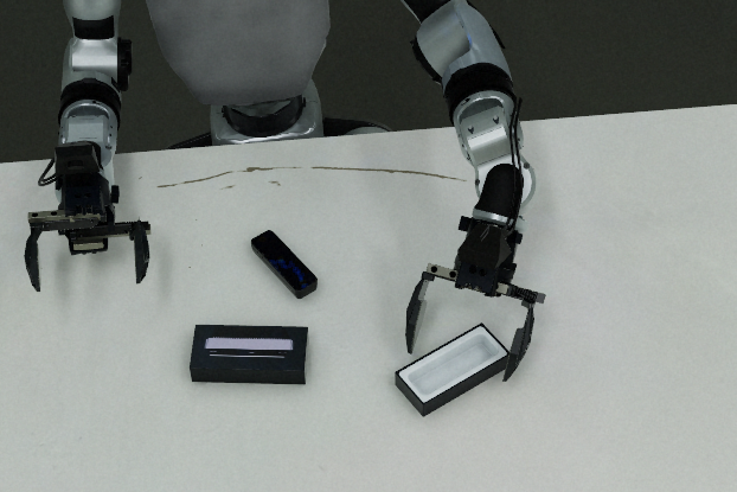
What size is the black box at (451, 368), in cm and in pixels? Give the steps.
Real size ≈ 10.7 cm
Endpoints: (405, 396), (499, 341)
Size in pixels = sqrt((499 - 405)^2 + (396 - 341)^2) = 109 px
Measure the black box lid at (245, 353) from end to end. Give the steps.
Real size ≈ 11.2 cm
Endpoints: (192, 352), (307, 355)
Size in pixels = sqrt((307 - 192)^2 + (355 - 352)^2) = 115 px
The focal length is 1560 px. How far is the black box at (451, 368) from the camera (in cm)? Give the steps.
Distance from the camera = focal length * real size / size in pixels = 1560 * 10.7 / 109 = 153.1 cm
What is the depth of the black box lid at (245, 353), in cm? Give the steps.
Distance from the camera = focal length * real size / size in pixels = 1560 * 11.2 / 115 = 151.9 cm
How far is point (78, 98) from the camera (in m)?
1.654
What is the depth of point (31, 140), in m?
2.857
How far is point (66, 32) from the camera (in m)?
3.044
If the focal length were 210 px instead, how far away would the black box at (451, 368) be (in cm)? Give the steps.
Distance from the camera = focal length * real size / size in pixels = 210 * 10.7 / 109 = 20.6 cm
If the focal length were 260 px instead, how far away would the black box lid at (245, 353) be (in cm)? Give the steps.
Distance from the camera = focal length * real size / size in pixels = 260 * 11.2 / 115 = 25.3 cm
